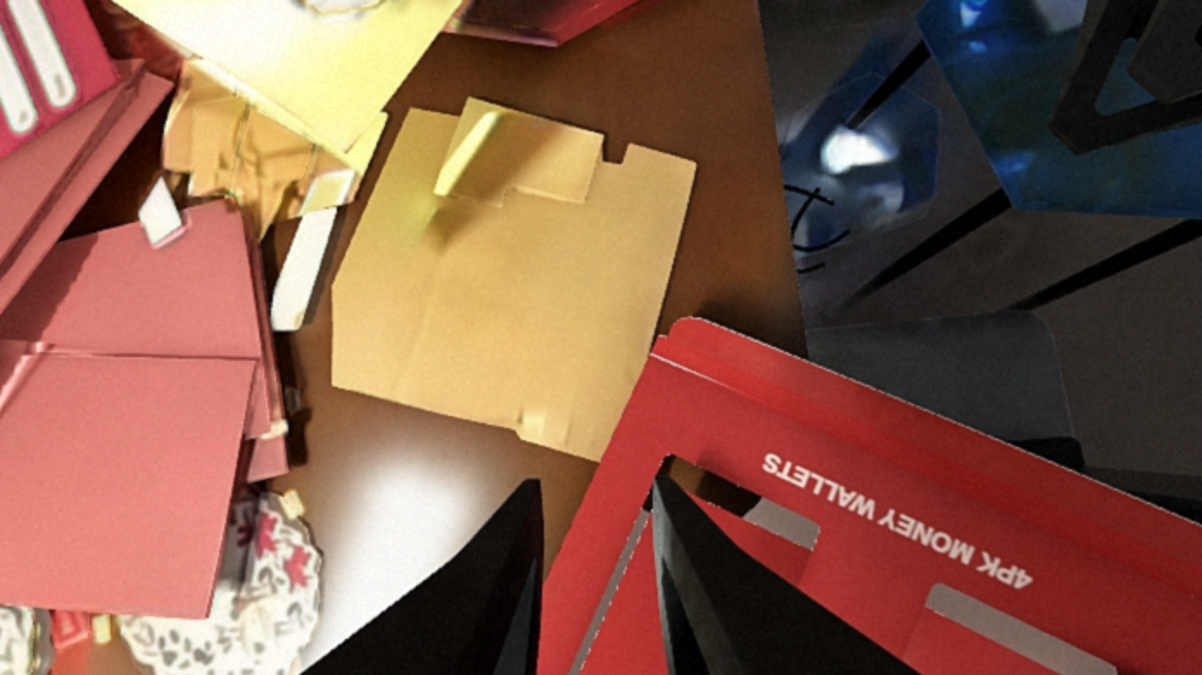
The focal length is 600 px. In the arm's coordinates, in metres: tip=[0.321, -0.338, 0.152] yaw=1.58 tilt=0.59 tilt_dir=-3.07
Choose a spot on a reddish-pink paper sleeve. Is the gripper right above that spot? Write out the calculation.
Reddish-pink paper sleeve: at (151, 294)
Going straight down, the gripper lands at: (610, 467)
Offset right in the image ≈ -0.180 m
Offset up in the image ≈ 0.071 m
Image right, in the arm's axes = (cos(yaw), sin(yaw)) = (cos(1.58), sin(1.58)) = (-0.009, 1.000)
Image up, in the arm's axes = (-sin(yaw), cos(yaw)) = (-1.000, -0.009)
Move = offset right × image right + offset up × image up = -0.180 × (-0.009, 1.000) + 0.071 × (-1.000, -0.009) = (-0.069, -0.181) m
New position = tip + move = (0.321, -0.338) + (-0.069, -0.181) = (0.252, -0.519) m
Distance to move = √((-0.069)² + (-0.181)²) = 0.194 m
Lined up (within 0.02 m)? 0.194 ≥ 0.02, so no
